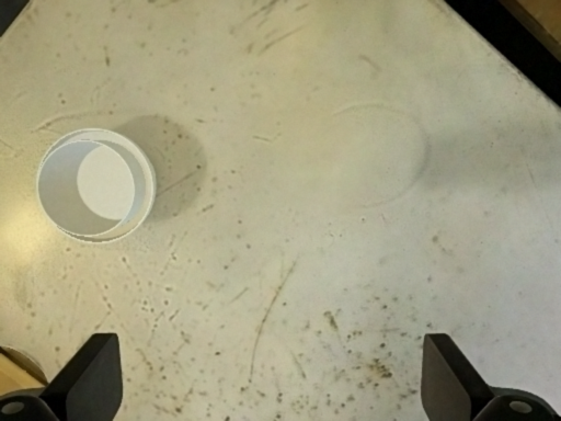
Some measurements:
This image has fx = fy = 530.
How far is the white round plastic container located at (91, 168) from the spot at pixel (270, 251)?
[A] 141 mm
[B] 75 mm
Answer: A
Report the depth value at the white round plastic container located at (91, 168).
[A] 374 mm
[B] 148 mm
[C] 235 mm
Answer: A
The spot at pixel (511, 59) or the spot at pixel (278, 382), farther from camera?
[A] the spot at pixel (278, 382)
[B] the spot at pixel (511, 59)
Answer: B
How far is the spot at pixel (270, 251) from me, looking through this camera?
[A] 200 mm
[B] 390 mm
[C] 761 mm
Answer: B
Determine the distance from the spot at pixel (511, 59) to the spot at pixel (483, 94).
[A] 4033 mm
[B] 537 mm
[C] 1052 mm
[D] 2060 mm
Answer: C
The spot at pixel (100, 47) is how far from the camera?
[A] 367 mm
[B] 1703 mm
[C] 790 mm
Answer: A
Estimate, in the real 3D scene, the distance from the spot at pixel (100, 47) to the spot at pixel (50, 16).
[A] 22 mm
[B] 67 mm
[C] 39 mm
Answer: C
